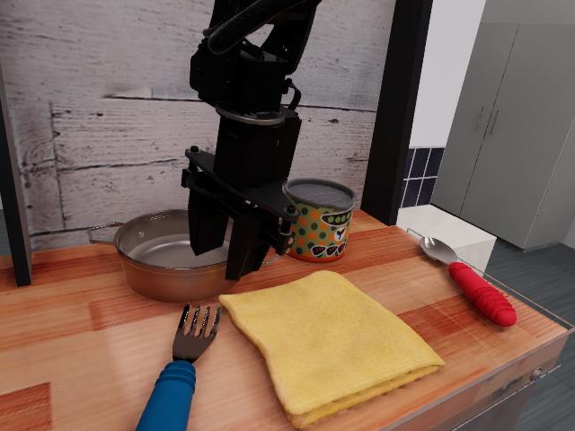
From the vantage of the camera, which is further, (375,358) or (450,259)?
(450,259)

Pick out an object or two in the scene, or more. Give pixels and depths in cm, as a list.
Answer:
- spoon (506, 315): 28.8 cm
- fork (163, 410): 18.3 cm
- yellow cloth (378, 354): 24.0 cm

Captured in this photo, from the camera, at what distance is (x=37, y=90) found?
284 mm

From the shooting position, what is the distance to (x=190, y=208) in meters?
0.271

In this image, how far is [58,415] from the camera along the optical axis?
0.196 metres

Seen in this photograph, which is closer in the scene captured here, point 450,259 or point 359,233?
point 450,259

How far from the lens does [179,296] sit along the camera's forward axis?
278mm

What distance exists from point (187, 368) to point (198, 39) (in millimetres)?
252

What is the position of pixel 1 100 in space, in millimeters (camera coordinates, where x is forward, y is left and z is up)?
(245, 175, 71)

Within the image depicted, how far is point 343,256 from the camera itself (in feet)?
1.237

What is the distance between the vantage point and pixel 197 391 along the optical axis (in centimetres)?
21.7

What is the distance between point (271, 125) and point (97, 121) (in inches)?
6.59

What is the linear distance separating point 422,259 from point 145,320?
0.264 metres

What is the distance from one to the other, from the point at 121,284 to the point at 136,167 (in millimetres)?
101

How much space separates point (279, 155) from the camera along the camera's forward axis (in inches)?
9.85

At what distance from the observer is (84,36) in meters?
0.285

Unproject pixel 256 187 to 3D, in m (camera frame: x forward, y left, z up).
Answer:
(0.249, 0.019, 0.018)

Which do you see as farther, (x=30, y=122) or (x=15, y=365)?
(x=30, y=122)
